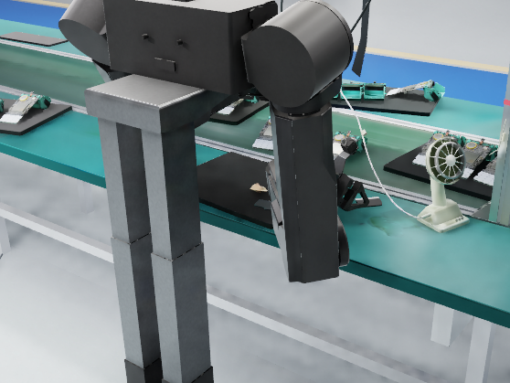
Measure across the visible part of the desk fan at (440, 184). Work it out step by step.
Actual size ≈ 19.3 cm
Endpoints: (438, 139), (444, 232)
Apparent size = √((444 − 438)² + (232 − 139)²) = 93 px
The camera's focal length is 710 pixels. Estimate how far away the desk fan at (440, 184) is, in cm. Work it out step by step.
Depth = focal length × actual size / apparent size = 710 × 19.3 / 93 = 147.3 cm
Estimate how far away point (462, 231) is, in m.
1.48
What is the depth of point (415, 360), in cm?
221.3
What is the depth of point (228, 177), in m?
1.72
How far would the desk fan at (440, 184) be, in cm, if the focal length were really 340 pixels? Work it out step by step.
Depth = focal length × actual size / apparent size = 340 × 19.3 / 93 = 70.6 cm
